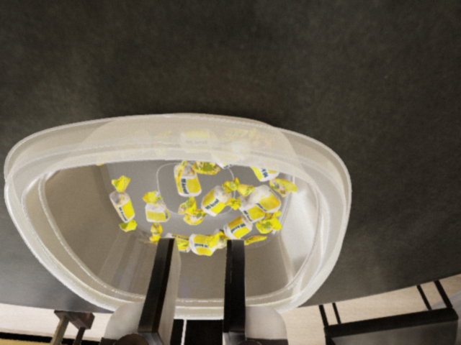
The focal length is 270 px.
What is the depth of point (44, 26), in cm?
13.1
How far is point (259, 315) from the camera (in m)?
0.09
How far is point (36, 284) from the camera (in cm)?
30.8
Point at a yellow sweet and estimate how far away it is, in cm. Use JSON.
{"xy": [187, 174], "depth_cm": 17.7}
